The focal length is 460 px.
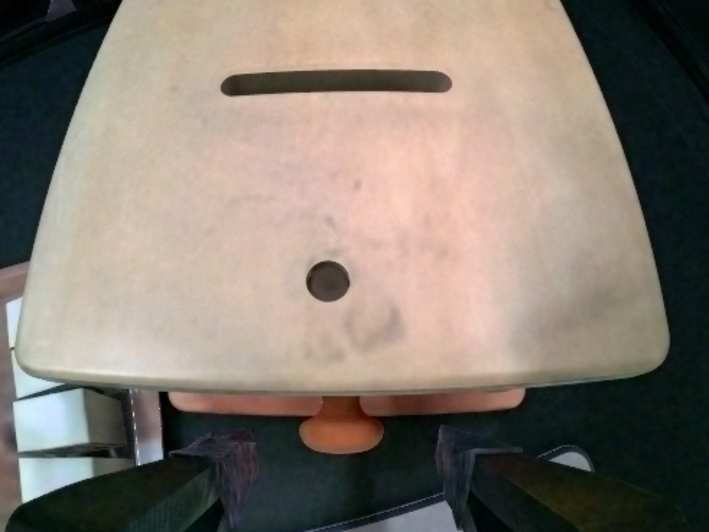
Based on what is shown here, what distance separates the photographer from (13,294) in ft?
0.66

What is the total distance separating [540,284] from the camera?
91 mm

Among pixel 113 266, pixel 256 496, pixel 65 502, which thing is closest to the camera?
pixel 65 502

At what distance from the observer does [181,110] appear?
0.352 ft

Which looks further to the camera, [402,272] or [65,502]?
[402,272]

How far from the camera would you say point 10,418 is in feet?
0.58

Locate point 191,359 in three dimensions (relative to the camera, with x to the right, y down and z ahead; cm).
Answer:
(-3.2, 1.8, 8.5)

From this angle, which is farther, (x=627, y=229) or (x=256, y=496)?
(x=256, y=496)

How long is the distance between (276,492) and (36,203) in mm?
207

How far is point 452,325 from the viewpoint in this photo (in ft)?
0.29

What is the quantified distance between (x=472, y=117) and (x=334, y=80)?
0.04 m

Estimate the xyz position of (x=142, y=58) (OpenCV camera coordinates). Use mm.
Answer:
(-61, -60, 115)

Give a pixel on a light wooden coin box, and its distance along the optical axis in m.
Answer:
(319,236), 0.095 m

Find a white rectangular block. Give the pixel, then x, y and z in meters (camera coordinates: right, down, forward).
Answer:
[52,414], at (-0.114, 0.056, 0.144)

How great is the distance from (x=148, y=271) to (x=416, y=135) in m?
0.07

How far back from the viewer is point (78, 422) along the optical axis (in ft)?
0.47

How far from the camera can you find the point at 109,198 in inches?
3.85

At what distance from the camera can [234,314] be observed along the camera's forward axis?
0.290 feet

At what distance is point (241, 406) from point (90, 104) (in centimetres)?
12.6
